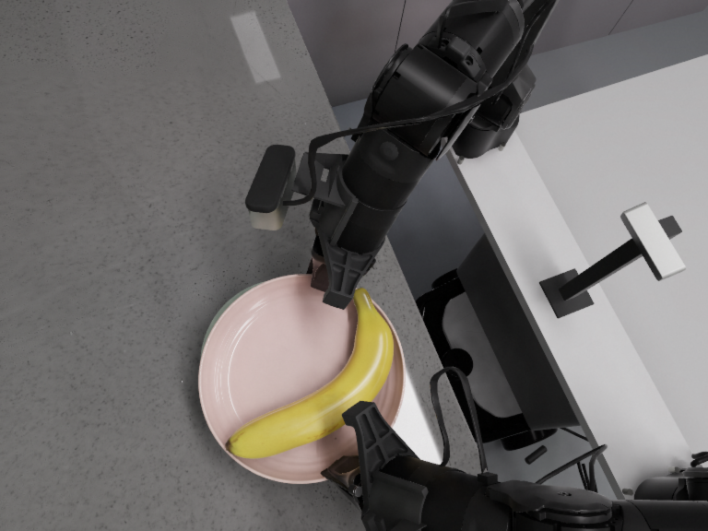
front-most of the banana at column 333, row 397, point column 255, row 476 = banana at column 333, row 397
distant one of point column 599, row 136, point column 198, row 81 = point column 599, row 136
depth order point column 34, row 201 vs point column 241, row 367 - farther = point column 34, row 201
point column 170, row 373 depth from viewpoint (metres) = 0.61
